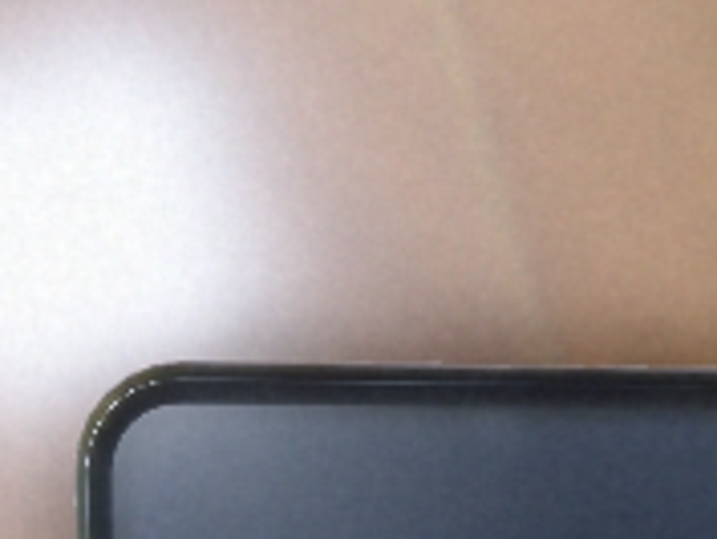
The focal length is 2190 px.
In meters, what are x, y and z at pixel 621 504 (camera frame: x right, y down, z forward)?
(0.024, 0.022, 0.201)

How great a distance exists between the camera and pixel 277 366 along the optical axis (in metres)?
0.20

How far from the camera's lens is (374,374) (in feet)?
0.67

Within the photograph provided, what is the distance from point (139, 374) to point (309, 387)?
0.02 metres

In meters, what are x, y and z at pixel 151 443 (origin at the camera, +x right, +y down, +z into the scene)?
(-0.019, 0.016, 0.205)

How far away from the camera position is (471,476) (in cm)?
20.3

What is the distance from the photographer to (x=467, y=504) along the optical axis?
203mm

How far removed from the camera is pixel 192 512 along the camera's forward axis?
0.672 feet

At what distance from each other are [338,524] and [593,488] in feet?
0.08

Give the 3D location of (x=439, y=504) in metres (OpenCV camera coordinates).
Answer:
(0.007, 0.022, 0.203)

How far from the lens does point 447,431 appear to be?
7.98 inches

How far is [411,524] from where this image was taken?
0.20m

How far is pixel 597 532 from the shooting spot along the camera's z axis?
0.20m

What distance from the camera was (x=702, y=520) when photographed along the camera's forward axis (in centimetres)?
20.1
